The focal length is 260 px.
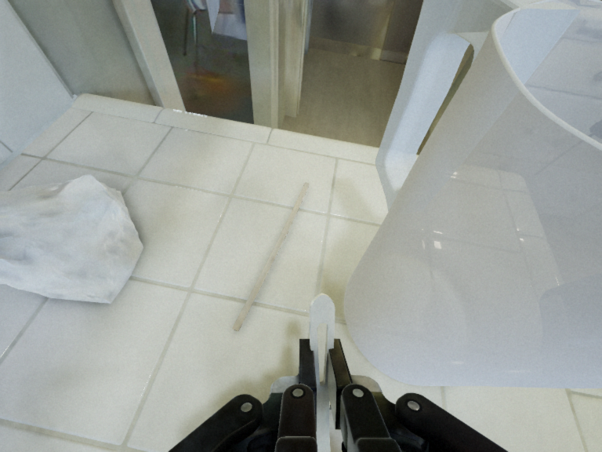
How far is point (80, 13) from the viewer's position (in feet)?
1.136

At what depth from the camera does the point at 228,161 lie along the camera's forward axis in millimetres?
320

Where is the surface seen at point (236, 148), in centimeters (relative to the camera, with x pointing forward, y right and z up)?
(33.3, -8.3, 10.0)

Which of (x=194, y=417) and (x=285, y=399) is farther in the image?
(x=194, y=417)

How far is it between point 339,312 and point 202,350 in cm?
11.8

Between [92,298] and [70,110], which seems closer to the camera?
[92,298]

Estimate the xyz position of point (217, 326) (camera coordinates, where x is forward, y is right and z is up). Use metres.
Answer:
(0.217, -0.070, -0.085)

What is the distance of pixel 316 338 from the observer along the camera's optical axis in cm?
12.8

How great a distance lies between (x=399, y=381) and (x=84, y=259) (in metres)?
0.275

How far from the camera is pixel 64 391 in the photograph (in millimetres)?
186

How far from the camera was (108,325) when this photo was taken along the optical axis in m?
0.211

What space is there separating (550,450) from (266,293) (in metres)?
0.244

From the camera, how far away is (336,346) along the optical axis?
132mm

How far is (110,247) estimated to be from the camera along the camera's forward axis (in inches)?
8.97

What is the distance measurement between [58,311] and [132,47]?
0.447 metres

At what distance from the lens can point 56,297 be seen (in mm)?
216

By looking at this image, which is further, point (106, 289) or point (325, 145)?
point (325, 145)
